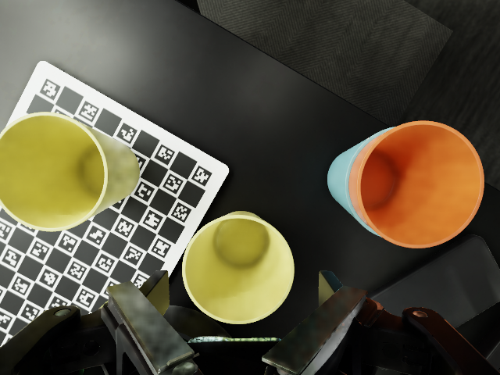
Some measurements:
Query: sideways and vertical correction to aim the gripper at the orange cup located at (x=406, y=182)?
Result: Right by 135 millimeters / up by 55 millimeters.
Query: Check whether the end effector's approach axis comes within 12 millimeters of the yellow cup located at (x=232, y=256).
Result: No.
Query: In the wrist view, how should the gripper be shifted to sit in line with the light blue cup located at (x=341, y=187)?
Result: Right by 70 millimeters / up by 53 millimeters.
Query: left or right of the jaws: pixel (x=284, y=266)
Result: Right.
Query: Compute the distance from the fingertips to pixel (x=102, y=154).
Result: 120 millimeters.
Query: Distance from the end of the fingers to pixel (x=9, y=189), please.
Result: 171 millimeters.
Query: Distance the end effector must still advance to draw level with the light blue cup located at (x=341, y=187)?
Result: 34 millimeters.
Query: how far forward must the claw go to be level with the yellow cup located at (x=232, y=256)
Result: 99 millimeters.
